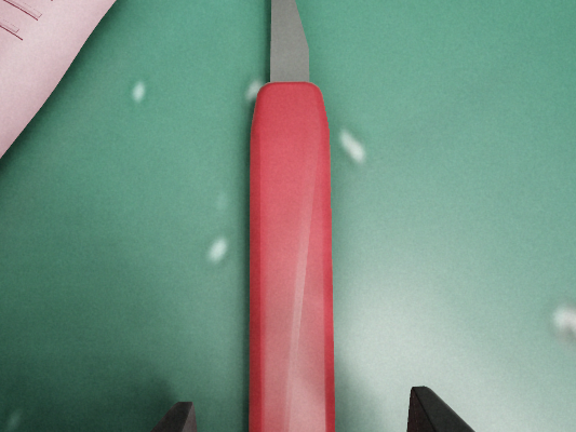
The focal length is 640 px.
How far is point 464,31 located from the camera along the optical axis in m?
0.156

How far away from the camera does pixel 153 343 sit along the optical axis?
13.6cm

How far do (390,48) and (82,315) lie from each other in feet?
0.308

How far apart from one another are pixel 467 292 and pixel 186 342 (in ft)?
0.201

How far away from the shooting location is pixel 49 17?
14.0cm

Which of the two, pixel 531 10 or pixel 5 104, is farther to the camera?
pixel 531 10

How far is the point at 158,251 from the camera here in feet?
0.465

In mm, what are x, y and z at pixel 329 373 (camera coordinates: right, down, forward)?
(8, 31, 127)

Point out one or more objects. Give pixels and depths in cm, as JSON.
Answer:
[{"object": "red handled knife", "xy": [300, 314], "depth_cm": 13.0}]

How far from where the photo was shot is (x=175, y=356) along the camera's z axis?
136mm

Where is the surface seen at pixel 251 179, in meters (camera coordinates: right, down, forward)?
(-0.008, -0.008, 0.139)

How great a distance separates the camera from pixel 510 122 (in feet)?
0.490

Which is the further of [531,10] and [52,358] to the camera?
[531,10]

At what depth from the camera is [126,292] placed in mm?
139

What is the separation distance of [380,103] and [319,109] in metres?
0.017

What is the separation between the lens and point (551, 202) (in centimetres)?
14.4

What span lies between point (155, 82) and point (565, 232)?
100mm
